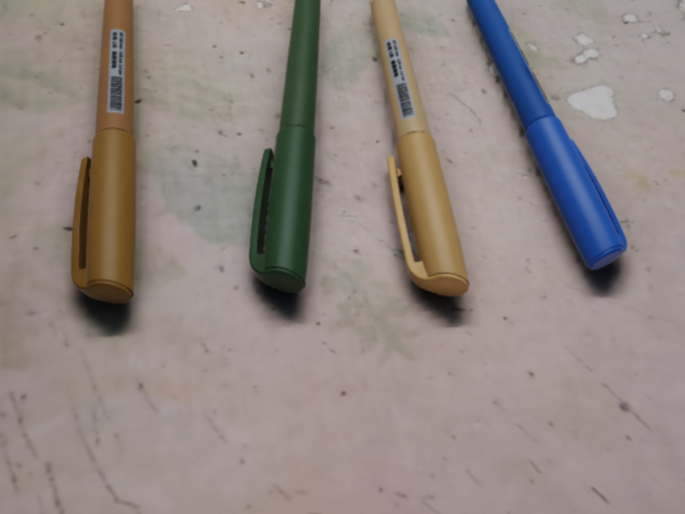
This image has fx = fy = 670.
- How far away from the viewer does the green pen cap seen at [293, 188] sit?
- Maybe 199 mm.
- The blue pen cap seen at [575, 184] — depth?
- I'd estimate 211 mm.
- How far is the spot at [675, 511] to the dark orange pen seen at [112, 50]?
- Close to 220 mm.
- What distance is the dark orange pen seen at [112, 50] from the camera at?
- 228 mm or so.
